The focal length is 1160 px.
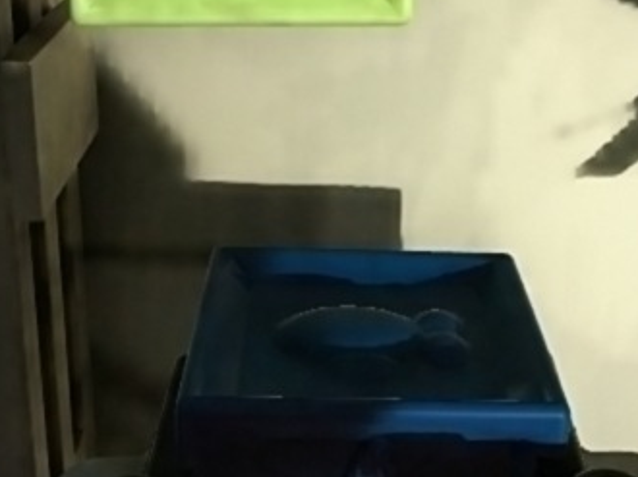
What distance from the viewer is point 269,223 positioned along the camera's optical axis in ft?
0.822

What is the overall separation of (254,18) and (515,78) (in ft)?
0.252

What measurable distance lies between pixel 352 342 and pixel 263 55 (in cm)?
8.0

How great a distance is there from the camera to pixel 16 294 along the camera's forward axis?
0.204m

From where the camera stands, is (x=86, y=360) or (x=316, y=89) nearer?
(x=316, y=89)

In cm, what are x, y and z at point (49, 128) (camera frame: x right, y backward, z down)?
(-4.7, -20.1, -1.9)

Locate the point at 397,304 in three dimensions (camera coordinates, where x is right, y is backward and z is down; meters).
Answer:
(0.013, -0.196, 0.011)

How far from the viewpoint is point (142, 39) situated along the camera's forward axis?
235 mm

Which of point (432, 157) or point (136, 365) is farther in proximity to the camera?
point (136, 365)

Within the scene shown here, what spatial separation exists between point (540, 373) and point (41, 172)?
89mm

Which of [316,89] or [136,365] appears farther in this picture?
[136,365]

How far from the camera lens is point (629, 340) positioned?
261 mm

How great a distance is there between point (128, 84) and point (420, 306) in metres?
0.083

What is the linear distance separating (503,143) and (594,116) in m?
0.020

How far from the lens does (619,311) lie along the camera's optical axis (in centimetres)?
25.8

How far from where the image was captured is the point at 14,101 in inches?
7.48

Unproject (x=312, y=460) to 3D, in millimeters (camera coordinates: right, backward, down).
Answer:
(-1, -165, 31)

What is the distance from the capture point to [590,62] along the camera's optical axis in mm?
235

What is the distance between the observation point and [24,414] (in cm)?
21.4

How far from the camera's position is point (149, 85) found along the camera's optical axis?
0.239 m

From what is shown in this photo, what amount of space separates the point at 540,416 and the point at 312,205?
0.100m
